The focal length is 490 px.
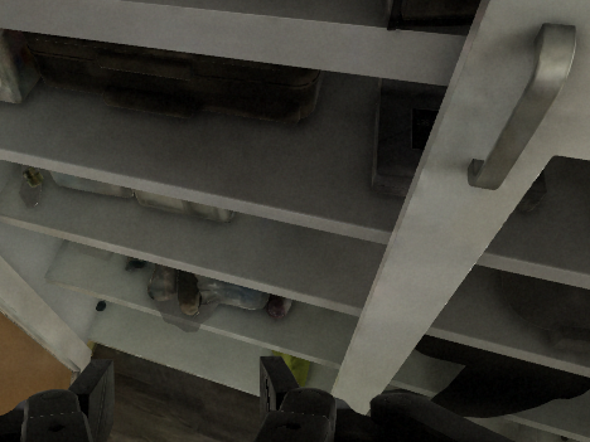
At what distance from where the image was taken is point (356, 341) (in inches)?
25.25

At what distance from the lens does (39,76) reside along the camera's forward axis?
0.605 meters

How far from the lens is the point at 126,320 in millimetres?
1227

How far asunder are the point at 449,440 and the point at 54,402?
3.22 inches

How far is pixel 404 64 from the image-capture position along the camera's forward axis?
31.2cm

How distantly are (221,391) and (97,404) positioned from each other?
48.40 inches

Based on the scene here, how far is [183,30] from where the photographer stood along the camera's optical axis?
31.7cm

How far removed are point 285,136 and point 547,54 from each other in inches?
14.08

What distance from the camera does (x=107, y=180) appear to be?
0.550 meters

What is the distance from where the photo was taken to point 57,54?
0.550m

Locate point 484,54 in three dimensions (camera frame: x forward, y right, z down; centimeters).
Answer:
(26.1, 9.0, -8.4)

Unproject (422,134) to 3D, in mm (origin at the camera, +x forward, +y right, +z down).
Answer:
(535, 123, -93)

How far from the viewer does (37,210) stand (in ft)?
2.396

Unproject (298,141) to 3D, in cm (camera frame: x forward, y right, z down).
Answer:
(56.8, -0.3, -9.4)

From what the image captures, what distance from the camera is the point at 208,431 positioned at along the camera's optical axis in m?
1.240
